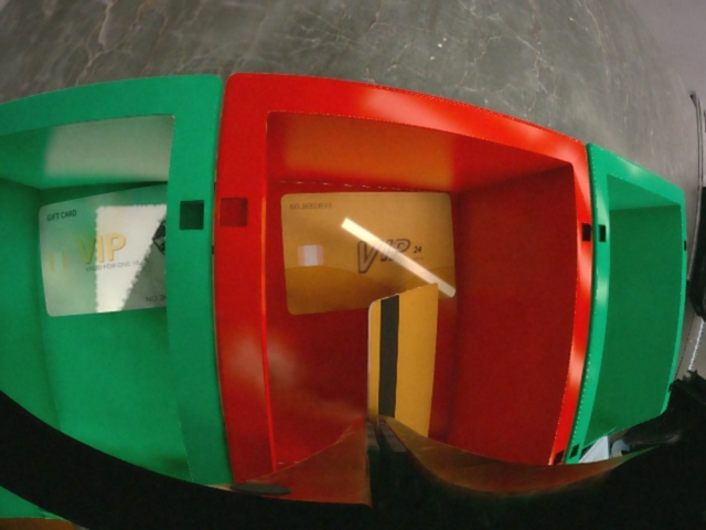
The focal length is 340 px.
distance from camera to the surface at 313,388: 15.2 centimeters
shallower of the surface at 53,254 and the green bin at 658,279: The surface at 53,254
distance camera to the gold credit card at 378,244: 15.7 centimeters
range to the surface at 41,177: 9.4 centimeters
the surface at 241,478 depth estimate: 7.0 centimeters
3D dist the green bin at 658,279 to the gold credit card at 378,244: 17.7 centimeters
